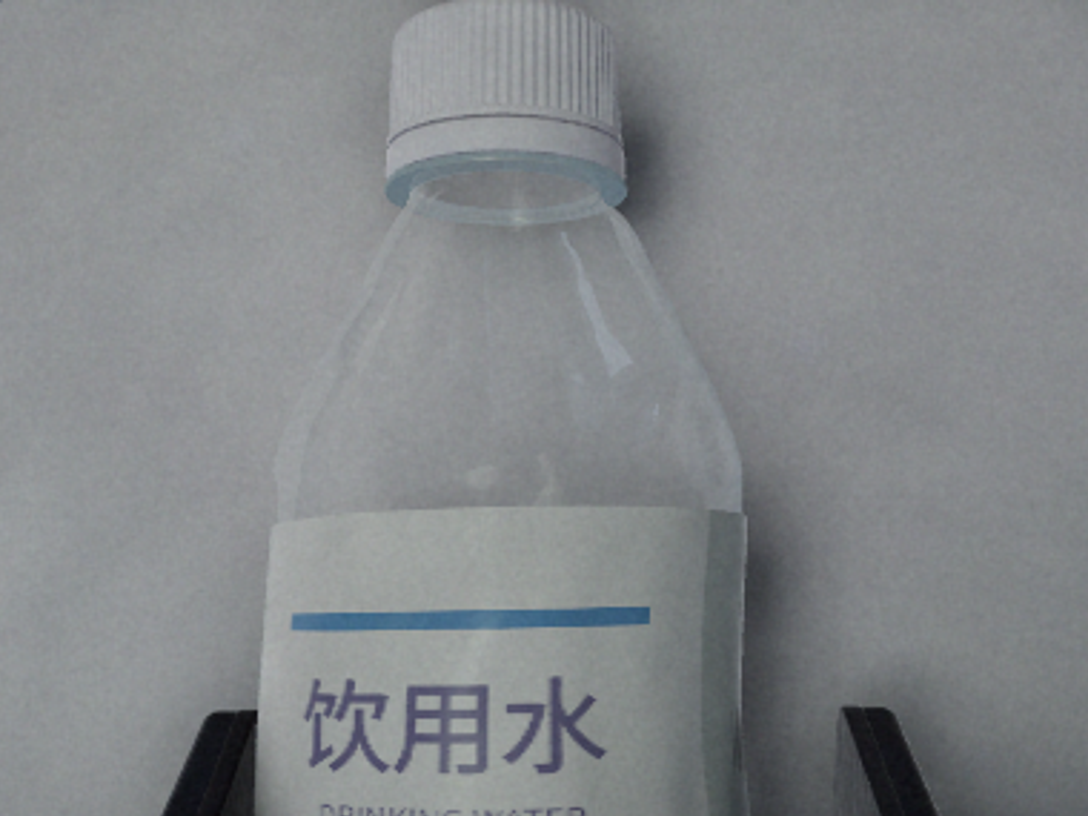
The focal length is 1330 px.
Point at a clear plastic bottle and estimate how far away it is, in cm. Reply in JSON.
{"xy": [511, 470], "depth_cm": 14.5}
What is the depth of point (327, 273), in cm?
20.9
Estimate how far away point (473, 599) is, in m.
0.142
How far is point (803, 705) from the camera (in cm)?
20.6
